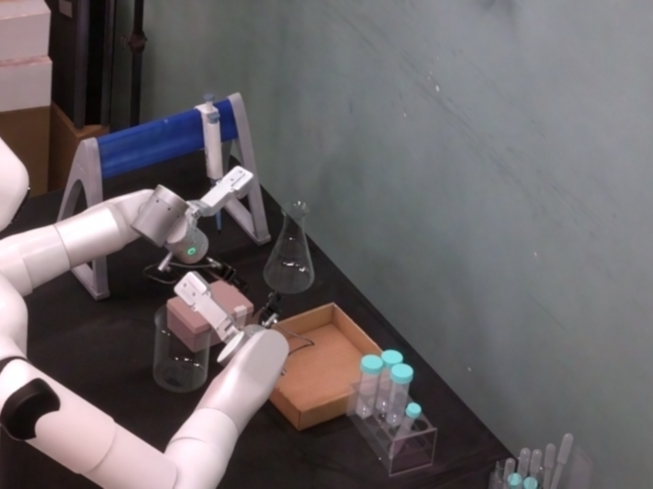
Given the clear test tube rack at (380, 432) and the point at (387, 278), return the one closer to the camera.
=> The clear test tube rack at (380, 432)
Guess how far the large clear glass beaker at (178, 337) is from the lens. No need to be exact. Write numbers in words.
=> Four hundred forty-four centimetres
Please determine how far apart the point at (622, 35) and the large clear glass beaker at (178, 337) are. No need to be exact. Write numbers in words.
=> Eighty-three centimetres
